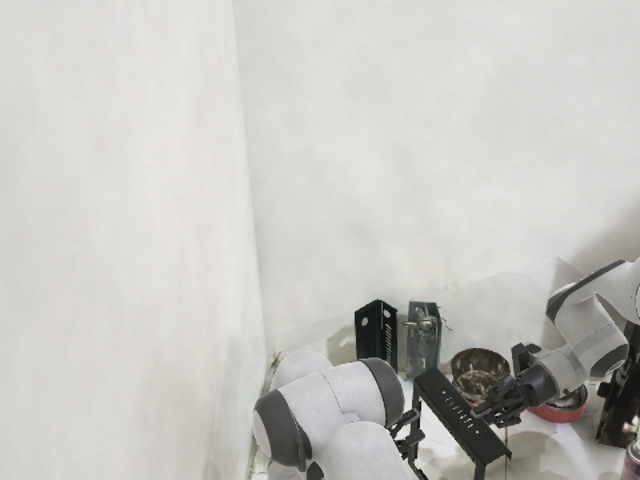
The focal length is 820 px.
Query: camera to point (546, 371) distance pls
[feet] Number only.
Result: 5.3
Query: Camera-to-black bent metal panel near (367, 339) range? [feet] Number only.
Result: 6.7
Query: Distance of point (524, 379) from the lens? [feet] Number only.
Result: 5.3
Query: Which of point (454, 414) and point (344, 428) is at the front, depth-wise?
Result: point (344, 428)
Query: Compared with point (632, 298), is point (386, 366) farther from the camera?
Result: No
